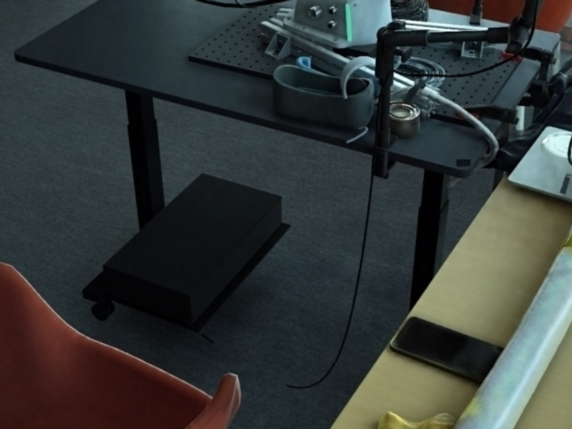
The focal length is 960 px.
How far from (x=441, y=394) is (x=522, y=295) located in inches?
9.73

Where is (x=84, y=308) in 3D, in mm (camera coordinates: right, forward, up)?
(-526, 2486, -245)

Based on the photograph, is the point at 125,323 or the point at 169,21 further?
the point at 125,323

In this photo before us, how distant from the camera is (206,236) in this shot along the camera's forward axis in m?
2.394

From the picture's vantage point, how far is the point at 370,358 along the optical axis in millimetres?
2313

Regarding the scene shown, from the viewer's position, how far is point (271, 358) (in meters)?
2.321

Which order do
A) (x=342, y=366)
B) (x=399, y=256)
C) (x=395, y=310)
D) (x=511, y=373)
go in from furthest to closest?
(x=399, y=256) → (x=395, y=310) → (x=342, y=366) → (x=511, y=373)

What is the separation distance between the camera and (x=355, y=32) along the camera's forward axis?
72.79 inches

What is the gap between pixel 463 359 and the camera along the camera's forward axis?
1.297m

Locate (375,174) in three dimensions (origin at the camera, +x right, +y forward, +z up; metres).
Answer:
(0.158, 1.699, 0.071)

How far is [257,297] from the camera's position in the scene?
251.1 centimetres

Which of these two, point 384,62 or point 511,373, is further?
point 384,62

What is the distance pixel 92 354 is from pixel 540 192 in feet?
2.769

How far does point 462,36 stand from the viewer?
4.846 ft

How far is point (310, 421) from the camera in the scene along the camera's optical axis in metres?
2.150

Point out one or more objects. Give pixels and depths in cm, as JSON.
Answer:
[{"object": "phone", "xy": [440, 350], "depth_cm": 131.2}, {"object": "long roll", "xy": [505, 382], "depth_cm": 119.5}]

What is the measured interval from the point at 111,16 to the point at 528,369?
132.3 cm

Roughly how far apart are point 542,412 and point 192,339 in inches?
50.56
